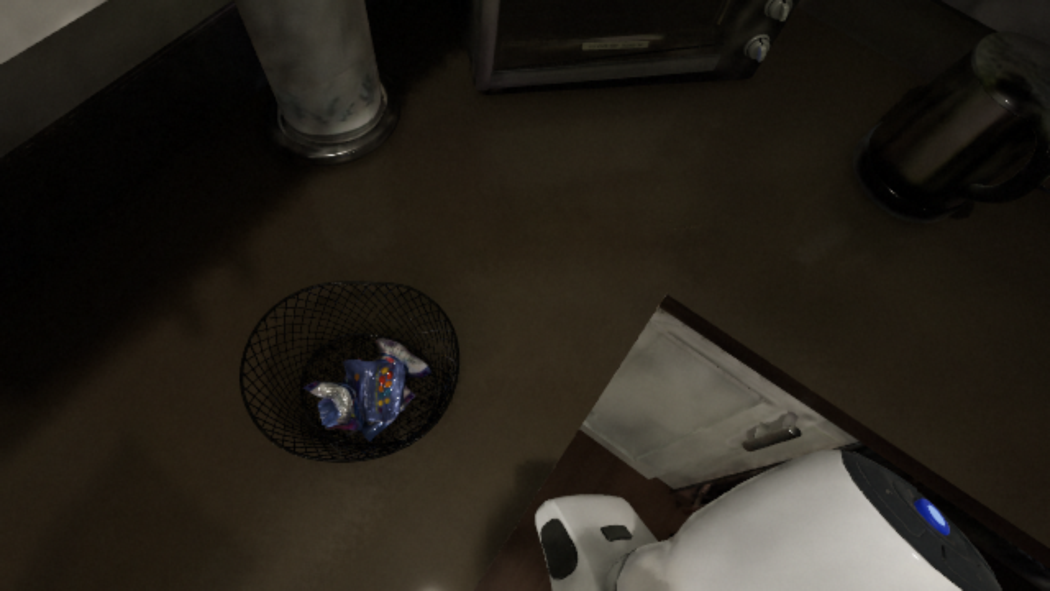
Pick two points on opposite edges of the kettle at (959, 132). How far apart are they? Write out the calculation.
Actual span ≈ 19.5 cm
Opposite edges: (959, 59), (959, 205)
Span in pixels = 205 - 59 = 146 px
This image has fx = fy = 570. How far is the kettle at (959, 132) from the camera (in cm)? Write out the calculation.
Distance from the camera = focal length × actual span / span in pixels = 570 × 19.5 / 146 = 76.1 cm
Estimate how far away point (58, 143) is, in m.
0.605
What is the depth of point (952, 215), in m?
0.847
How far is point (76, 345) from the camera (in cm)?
61.8
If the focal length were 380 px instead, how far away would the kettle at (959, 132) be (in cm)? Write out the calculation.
Distance from the camera = focal length × actual span / span in pixels = 380 × 19.5 / 146 = 50.8 cm
